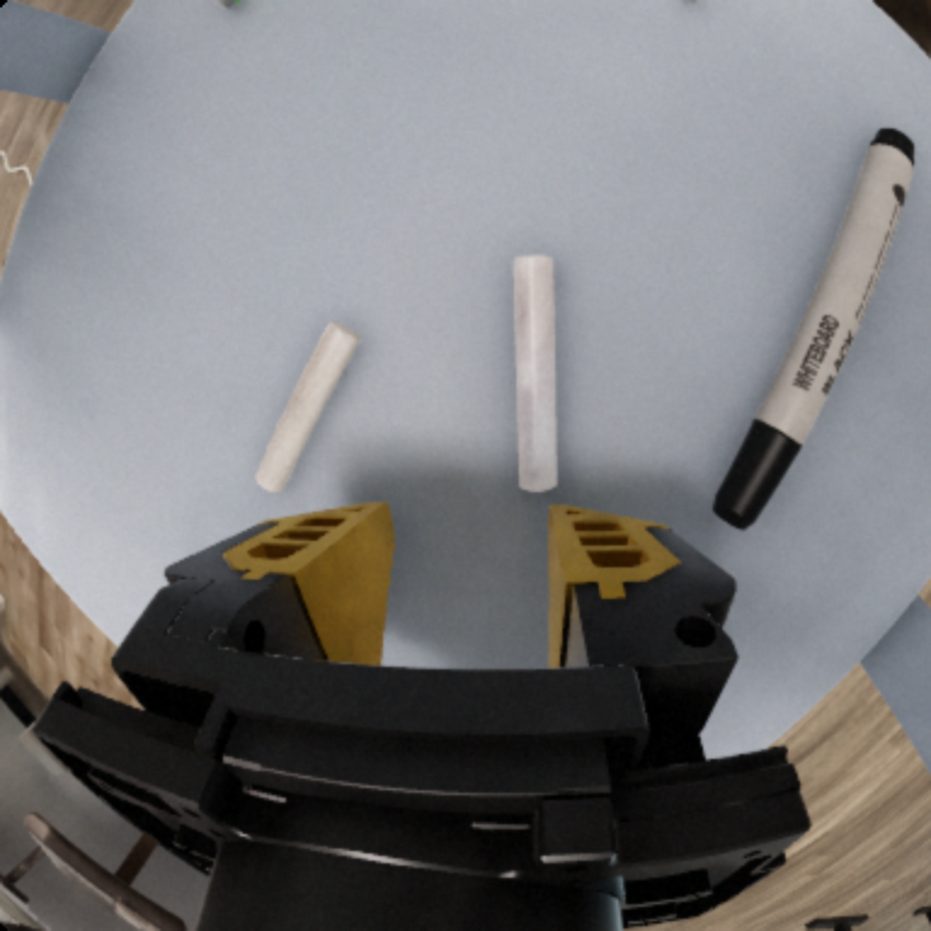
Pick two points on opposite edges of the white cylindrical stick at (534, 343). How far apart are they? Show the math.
Actual size ≈ 6.2 cm
Edges: (533, 255), (537, 492)
Apparent size = √((537 - 533)² + (492 - 255)²) = 237 px
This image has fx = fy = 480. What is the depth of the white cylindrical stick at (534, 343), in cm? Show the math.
Depth = focal length · actual size / apparent size = 480 · 6.2 / 237 = 12.6 cm
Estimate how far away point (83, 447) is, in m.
0.14
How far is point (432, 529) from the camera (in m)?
0.14
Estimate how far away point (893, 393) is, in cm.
12.5
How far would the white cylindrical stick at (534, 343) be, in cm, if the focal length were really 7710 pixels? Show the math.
Depth = focal length · actual size / apparent size = 7710 · 6.2 / 237 = 201.7 cm
